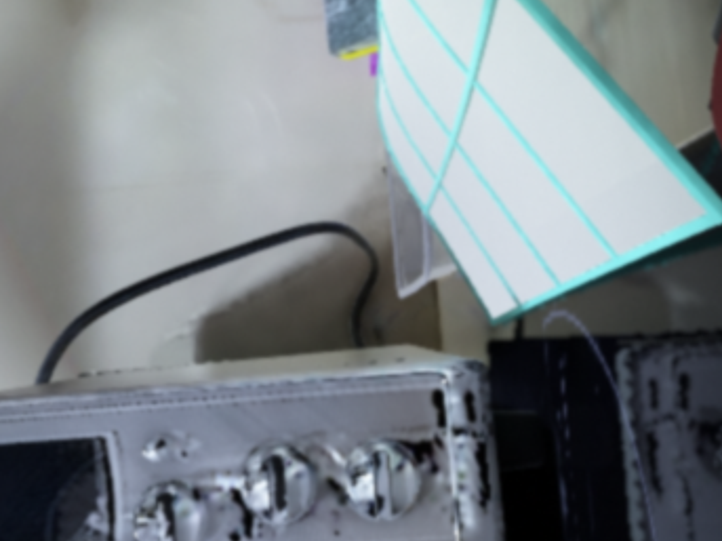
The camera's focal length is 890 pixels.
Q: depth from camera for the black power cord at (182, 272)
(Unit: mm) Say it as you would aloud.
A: five hundred fifty-six millimetres
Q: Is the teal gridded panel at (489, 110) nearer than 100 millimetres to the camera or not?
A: no
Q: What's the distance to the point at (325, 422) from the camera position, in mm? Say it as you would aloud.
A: three hundred sixty-nine millimetres
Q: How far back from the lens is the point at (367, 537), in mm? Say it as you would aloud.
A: three hundred sixty-eight millimetres
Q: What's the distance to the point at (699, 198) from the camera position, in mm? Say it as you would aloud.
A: one hundred eighty-nine millimetres
